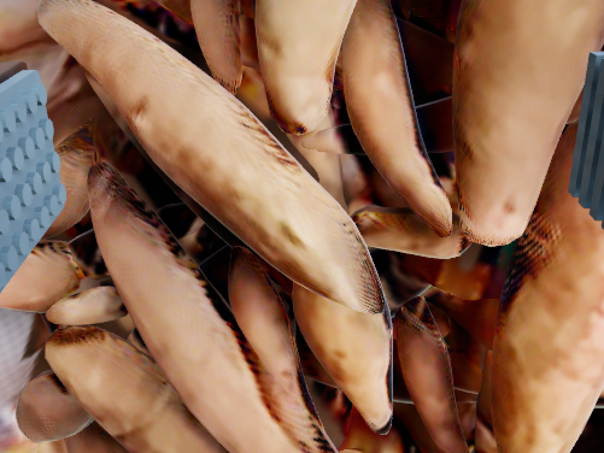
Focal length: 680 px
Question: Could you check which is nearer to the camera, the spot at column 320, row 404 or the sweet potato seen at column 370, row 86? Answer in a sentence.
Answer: Looking at the spot at column 320, row 404 and the sweet potato seen at column 370, row 86, the camera sits closer to the sweet potato seen at column 370, row 86.

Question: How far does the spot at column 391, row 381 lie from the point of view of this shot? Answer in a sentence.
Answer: The spot at column 391, row 381 has a depth from the camera of 19.5 centimetres.

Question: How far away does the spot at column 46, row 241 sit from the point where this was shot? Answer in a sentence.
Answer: From where the picture was taken, the spot at column 46, row 241 is about 25.0 centimetres away.

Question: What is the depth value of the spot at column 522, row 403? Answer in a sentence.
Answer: The depth of the spot at column 522, row 403 is 17.2 centimetres.

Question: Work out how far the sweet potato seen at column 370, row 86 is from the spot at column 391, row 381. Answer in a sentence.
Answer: distance from the sweet potato seen at column 370, row 86 to the spot at column 391, row 381 is roughly 8.4 centimetres

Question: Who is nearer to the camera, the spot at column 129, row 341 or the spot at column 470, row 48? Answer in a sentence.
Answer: Of the spot at column 129, row 341 and the spot at column 470, row 48, nearest the camera position is the spot at column 470, row 48.

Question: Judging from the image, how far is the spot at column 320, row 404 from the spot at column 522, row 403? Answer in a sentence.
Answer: The direct distance between the spot at column 320, row 404 and the spot at column 522, row 403 works out to 7.5 centimetres.

